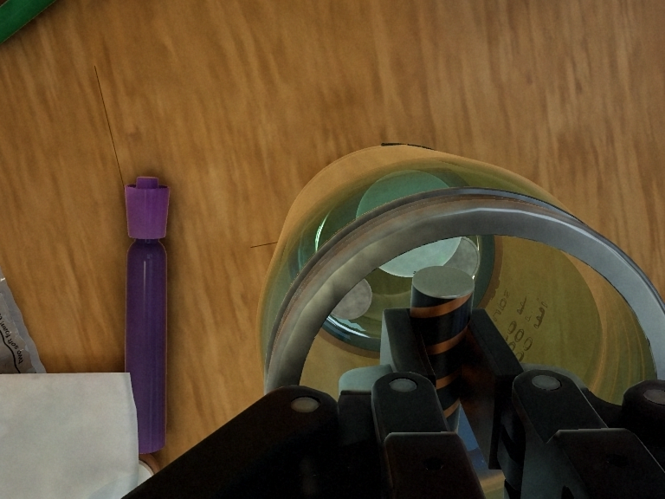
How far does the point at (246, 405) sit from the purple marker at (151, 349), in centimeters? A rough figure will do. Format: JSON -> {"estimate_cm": 5}
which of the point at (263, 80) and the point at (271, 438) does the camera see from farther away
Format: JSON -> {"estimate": "point at (263, 80)"}
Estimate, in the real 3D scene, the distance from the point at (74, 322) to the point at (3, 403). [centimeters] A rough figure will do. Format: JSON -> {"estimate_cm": 4}
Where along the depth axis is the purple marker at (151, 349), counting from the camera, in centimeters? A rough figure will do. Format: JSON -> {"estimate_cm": 29}
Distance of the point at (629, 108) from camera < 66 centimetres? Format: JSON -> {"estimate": true}
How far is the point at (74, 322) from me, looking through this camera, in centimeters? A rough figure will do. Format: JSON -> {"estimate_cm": 30}
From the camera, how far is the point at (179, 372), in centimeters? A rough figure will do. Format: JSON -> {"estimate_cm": 31}
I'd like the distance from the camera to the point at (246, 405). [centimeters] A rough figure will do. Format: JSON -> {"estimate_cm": 31}
